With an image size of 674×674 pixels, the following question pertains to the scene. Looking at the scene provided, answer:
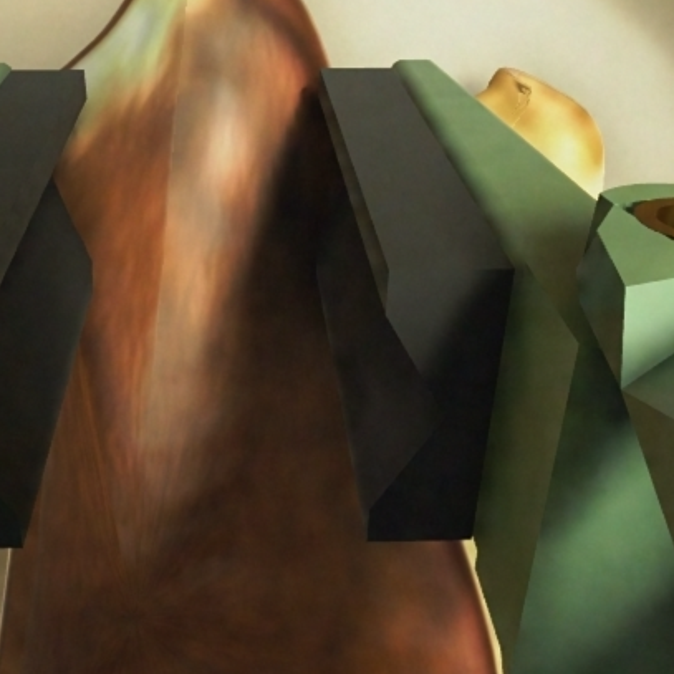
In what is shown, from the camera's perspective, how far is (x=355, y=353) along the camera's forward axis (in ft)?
0.263

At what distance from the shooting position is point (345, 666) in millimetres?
111

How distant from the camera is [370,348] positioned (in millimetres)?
78

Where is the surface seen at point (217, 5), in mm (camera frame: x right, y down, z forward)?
(-13, -35, 100)

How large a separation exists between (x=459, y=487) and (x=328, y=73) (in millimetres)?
50

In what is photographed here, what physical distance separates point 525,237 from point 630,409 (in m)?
0.021

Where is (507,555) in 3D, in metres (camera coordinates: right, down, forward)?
(0.010, 0.014, 0.058)

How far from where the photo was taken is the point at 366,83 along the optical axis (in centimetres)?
9.4

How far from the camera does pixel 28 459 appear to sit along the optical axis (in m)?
0.067

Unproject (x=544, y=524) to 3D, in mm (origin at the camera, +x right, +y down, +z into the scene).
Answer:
(11, 10, 52)

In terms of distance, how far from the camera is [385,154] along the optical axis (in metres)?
0.075

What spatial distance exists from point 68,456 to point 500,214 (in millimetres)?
61

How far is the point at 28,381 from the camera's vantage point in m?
0.073

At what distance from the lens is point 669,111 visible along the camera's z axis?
0.461 ft

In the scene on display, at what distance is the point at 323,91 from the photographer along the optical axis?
9.5 cm

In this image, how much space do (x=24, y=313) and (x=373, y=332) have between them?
3.0 centimetres
